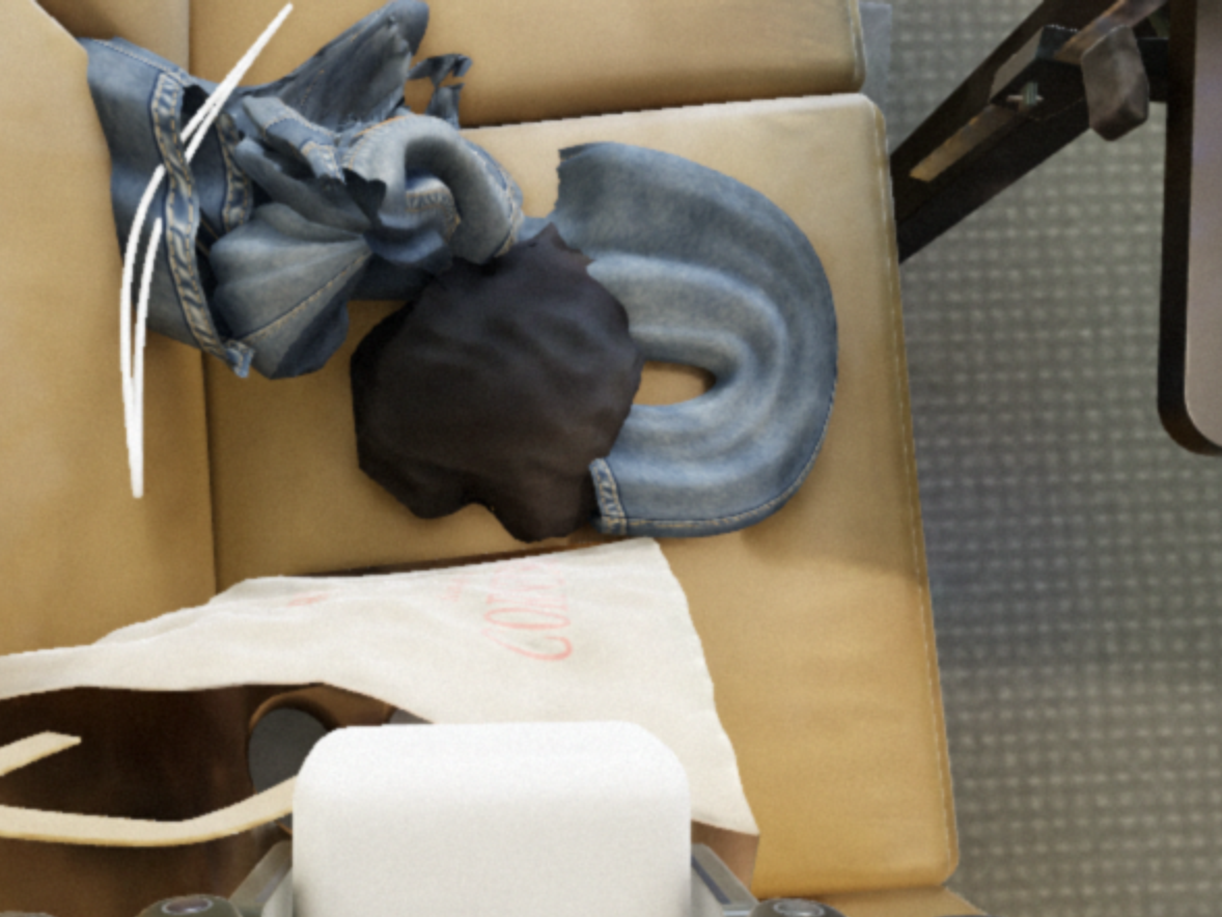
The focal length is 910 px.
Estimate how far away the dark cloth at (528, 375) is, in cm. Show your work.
Physical size ~ 19.6 cm
Edge pixels: (400, 504), (609, 294)
Apparent size = sqrt((609 - 400)**2 + (504 - 294)**2) = 296 px
Depth = focal length * physical size / apparent size = 910 * 19.6 / 296 = 60.3 cm
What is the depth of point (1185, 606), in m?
1.083
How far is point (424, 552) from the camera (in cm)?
64.7
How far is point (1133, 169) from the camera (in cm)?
112.4
